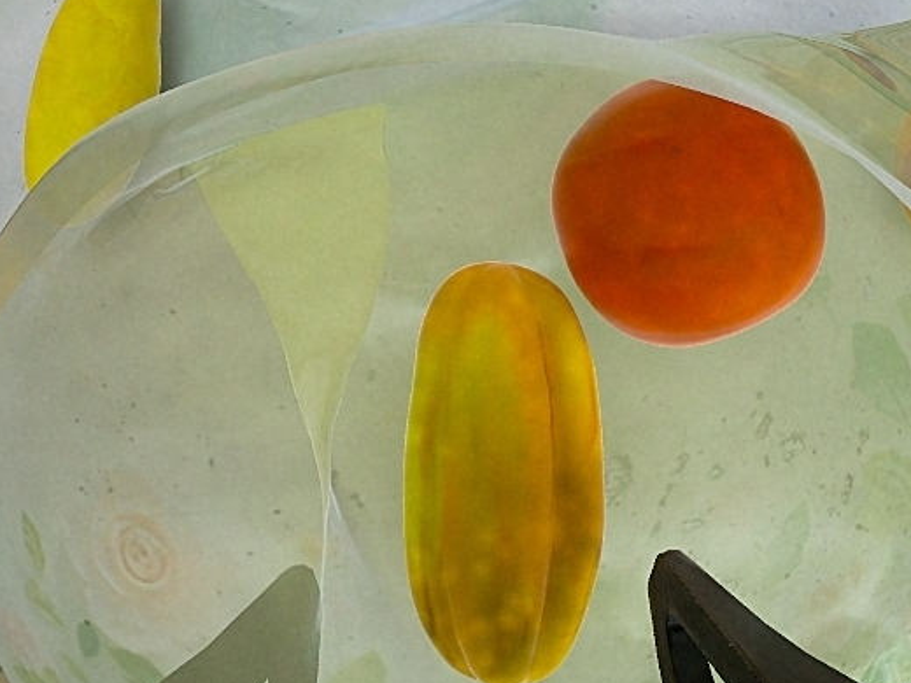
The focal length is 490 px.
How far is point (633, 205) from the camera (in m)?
0.09
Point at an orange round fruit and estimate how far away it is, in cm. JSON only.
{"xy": [745, 239], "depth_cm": 8.4}
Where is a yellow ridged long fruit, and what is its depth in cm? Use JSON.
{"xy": [468, 487], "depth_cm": 10.1}
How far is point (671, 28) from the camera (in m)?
0.14
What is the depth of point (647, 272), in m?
0.10
